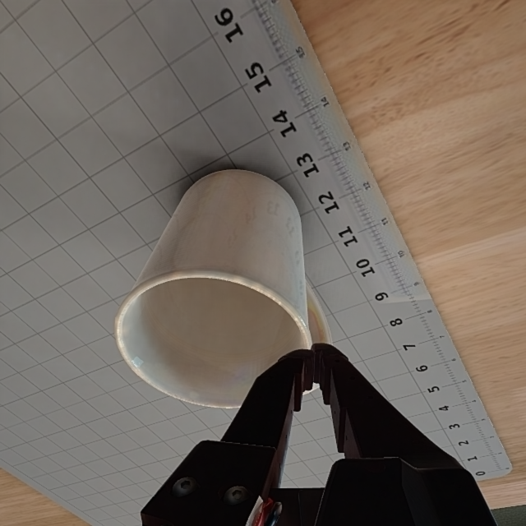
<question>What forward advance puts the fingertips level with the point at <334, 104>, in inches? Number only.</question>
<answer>3.8</answer>
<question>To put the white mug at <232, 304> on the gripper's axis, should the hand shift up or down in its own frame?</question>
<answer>down</answer>
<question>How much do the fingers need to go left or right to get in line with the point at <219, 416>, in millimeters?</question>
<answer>left by 40</answer>
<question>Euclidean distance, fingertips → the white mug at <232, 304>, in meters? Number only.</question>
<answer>0.095</answer>
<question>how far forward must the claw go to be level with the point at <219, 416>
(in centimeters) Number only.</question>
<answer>16.0</answer>
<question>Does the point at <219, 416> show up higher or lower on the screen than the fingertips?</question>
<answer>lower</answer>
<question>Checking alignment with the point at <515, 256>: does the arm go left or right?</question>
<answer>right</answer>
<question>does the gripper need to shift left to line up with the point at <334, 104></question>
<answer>no</answer>
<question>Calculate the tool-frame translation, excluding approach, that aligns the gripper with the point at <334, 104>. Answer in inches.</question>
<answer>right by 1.2 / up by 3.0</answer>
